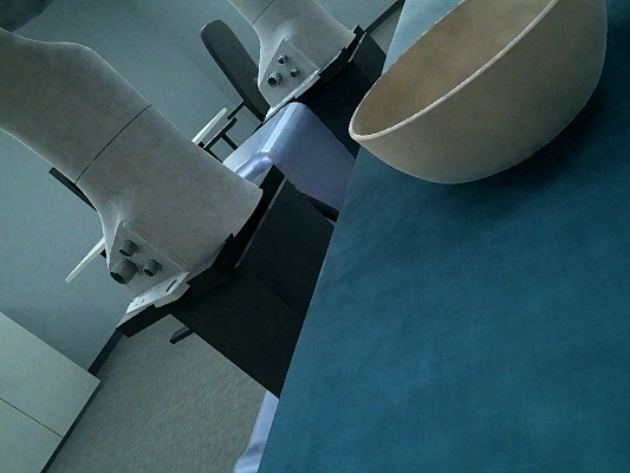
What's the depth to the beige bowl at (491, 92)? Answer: 168 mm
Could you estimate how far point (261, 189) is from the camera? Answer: 502 mm
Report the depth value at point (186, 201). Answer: 439 mm
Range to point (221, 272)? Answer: 419 mm
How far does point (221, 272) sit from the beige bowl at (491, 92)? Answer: 302 mm
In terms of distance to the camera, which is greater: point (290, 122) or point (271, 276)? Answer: point (290, 122)
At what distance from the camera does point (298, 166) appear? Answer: 630 mm
